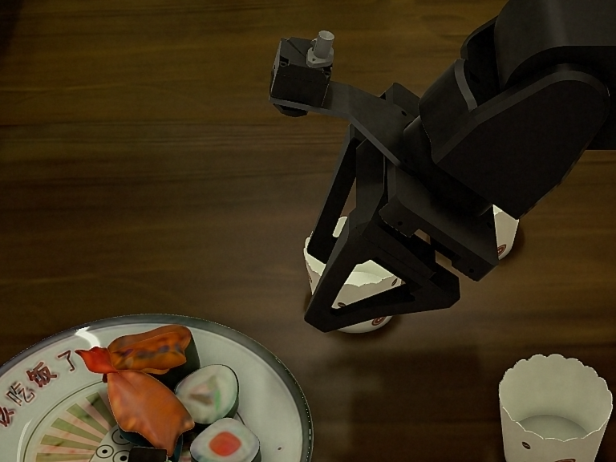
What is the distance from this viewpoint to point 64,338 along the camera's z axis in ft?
3.02

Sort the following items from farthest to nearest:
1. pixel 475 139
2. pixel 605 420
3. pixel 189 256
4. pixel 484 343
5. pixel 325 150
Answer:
pixel 325 150
pixel 189 256
pixel 484 343
pixel 605 420
pixel 475 139

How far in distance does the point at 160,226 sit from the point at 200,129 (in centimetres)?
10.4

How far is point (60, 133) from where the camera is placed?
110.7 cm

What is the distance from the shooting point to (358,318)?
32.25 inches

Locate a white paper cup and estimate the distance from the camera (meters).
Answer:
(565, 407), 0.885 meters

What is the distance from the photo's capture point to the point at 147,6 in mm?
1227

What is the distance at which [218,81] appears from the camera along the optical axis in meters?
1.15

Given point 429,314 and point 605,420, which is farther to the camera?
point 429,314

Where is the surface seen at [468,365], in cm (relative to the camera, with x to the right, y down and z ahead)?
(9.1, 7.7, 92.9)

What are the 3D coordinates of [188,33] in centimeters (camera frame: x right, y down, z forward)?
(-8.8, -14.6, 119.8)

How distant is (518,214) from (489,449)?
0.549 feet

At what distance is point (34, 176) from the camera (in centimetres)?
107.1

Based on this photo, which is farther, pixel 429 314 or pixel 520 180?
pixel 429 314

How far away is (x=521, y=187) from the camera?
76.0 centimetres

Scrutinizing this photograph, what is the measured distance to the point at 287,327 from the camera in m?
0.96

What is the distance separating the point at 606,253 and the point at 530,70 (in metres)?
0.29

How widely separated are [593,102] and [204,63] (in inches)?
19.16

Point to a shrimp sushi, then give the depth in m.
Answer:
[138, 413], 0.856 m
